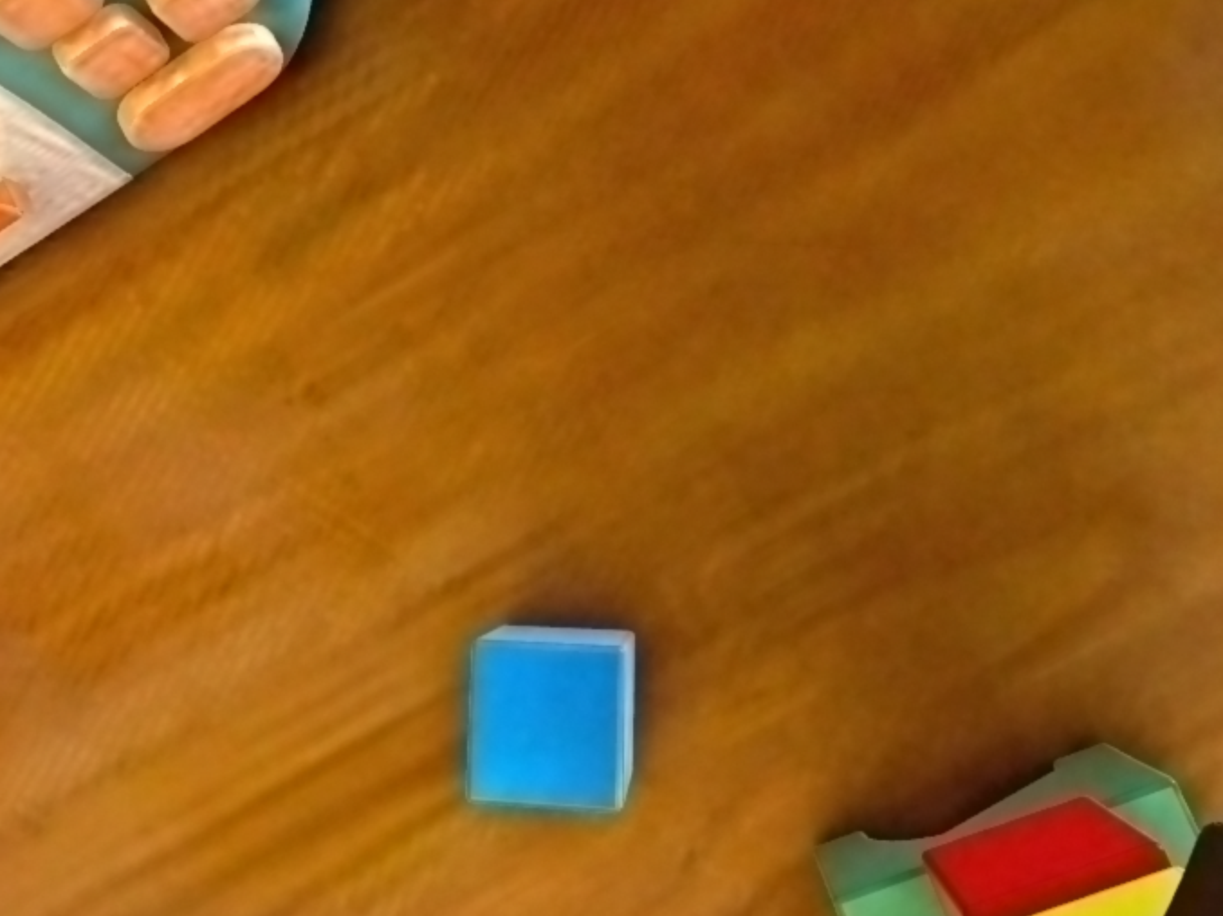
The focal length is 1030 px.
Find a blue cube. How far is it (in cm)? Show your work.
Pixel: (570, 758)
Edges: (548, 807), (555, 627)
Span in the image = sqrt((555 - 548)^2 + (807 - 627)^2) = 180 px
Real span ≈ 3.4 cm
Depth = focal length * real span / span in the image = 1030 * 3.4 / 180 = 19.5 cm
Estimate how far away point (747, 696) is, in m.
0.213
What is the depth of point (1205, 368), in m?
0.210
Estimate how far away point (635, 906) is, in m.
0.211
